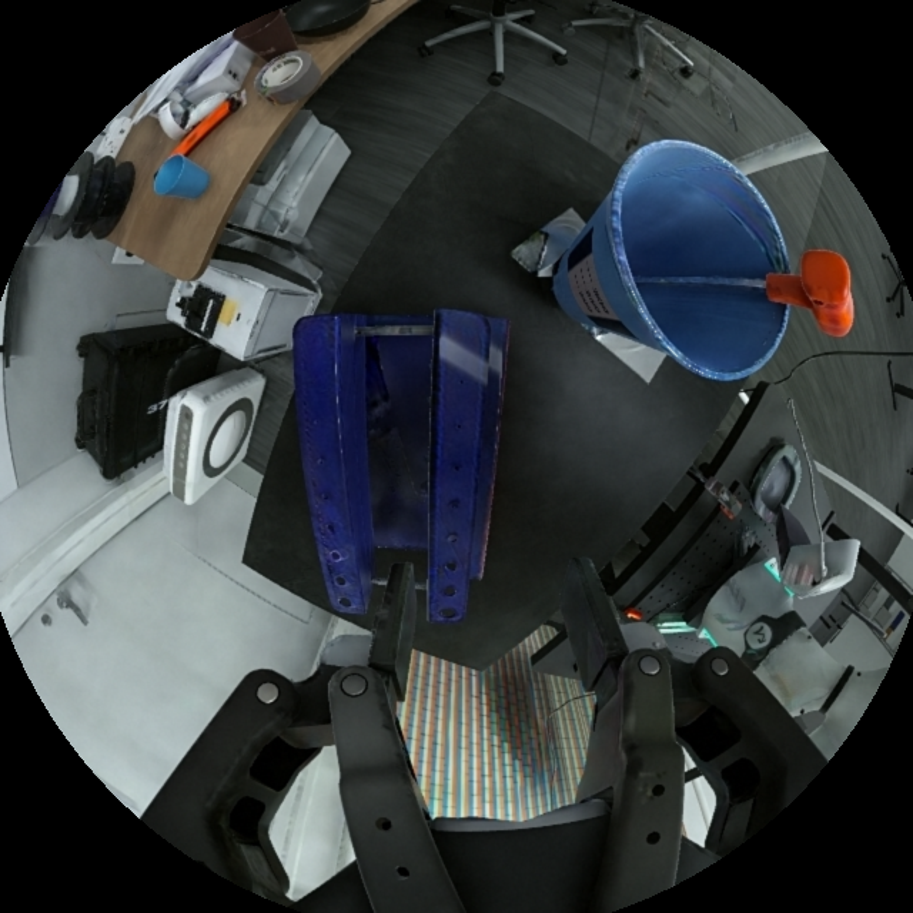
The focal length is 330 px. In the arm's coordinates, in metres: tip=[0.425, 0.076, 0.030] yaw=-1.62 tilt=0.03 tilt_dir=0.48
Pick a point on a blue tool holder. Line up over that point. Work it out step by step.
Blue tool holder: pixel (424, 378)
Going straight down, the gripper lands at: (476, 449)
Offset right in the image ~ -0.035 m
Offset up in the image ~ 0.040 m
Image right, in the arm's axes = (cos(yaw), sin(yaw)) = (cos(-1.62), sin(-1.62)) = (-0.049, -0.999)
Image up, in the arm's axes = (-sin(yaw), cos(yaw)) = (0.999, -0.049)
Move = offset right * image right + offset up * image up = -0.035 * (-0.049, -0.999) + 0.040 * (0.999, -0.049) = (0.042, 0.033) m
Goal = tip + move = (0.425, 0.076) + (0.042, 0.033) = (0.467, 0.109) m
Length of the move = sqrt(0.042**2 + 0.033**2) = 0.053 m
Already lined up (within 0.02 m)? 0.053 >= 0.02, so no
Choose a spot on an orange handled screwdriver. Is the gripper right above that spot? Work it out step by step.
Orange handled screwdriver: pixel (775, 283)
Going straight down, the gripper lands at: (476, 449)
Offset right in the image ~ 0.110 m
Offset up in the image ~ 0.109 m
Image right, in the arm's axes = (cos(yaw), sin(yaw)) = (cos(-1.62), sin(-1.62)) = (-0.049, -0.999)
Image up, in the arm's axes = (-sin(yaw), cos(yaw)) = (0.999, -0.049)
Move = offset right * image right + offset up * image up = 0.110 * (-0.049, -0.999) + 0.109 * (0.999, -0.049) = (0.104, -0.115) m
Goal = tip + move = (0.425, 0.076) + (0.104, -0.115) = (0.529, -0.039) m
Length of the move = sqrt(0.104**2 + (-0.115)**2) = 0.155 m
Lined up (within 0.02 m)? 0.155 >= 0.02, so no
